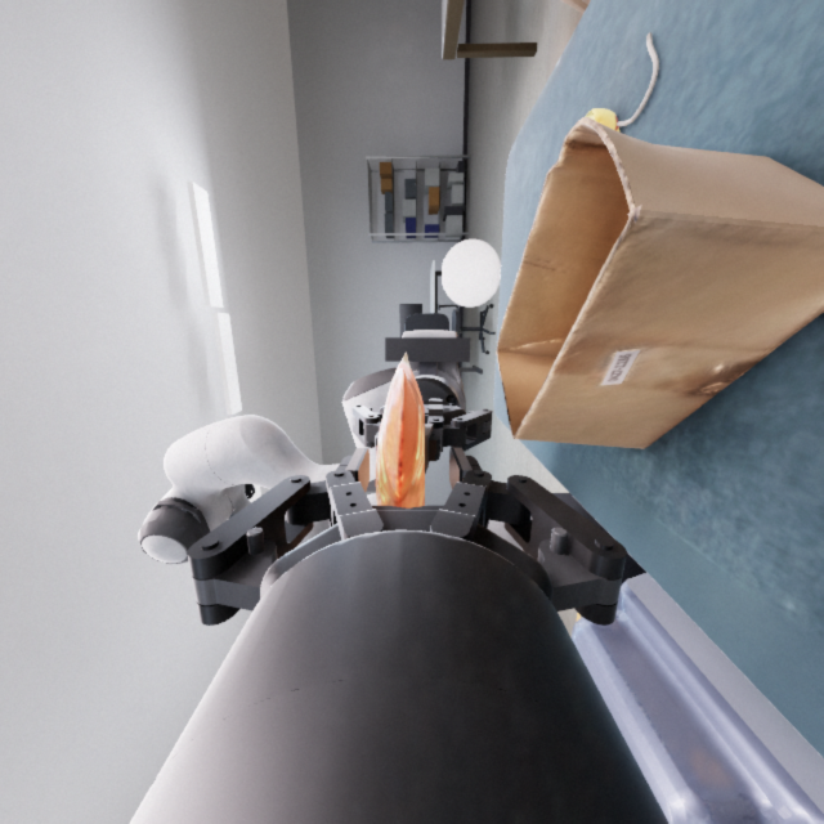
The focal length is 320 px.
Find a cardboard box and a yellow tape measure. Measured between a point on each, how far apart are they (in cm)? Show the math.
Cardboard box: pixel (600, 285), depth ≈ 19.0 cm
Yellow tape measure: pixel (596, 115), depth ≈ 39.0 cm
Difference in the image plane ≈ 30.8 cm
Depth difference = 39.0 - 19.0 = 20.0 cm
Distance = √(difference in the image plane² + depth difference²) = √(30.8² + 20.0²) = 36.7 cm
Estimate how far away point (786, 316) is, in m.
0.20
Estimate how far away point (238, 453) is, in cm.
47.5
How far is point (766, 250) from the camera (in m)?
0.17
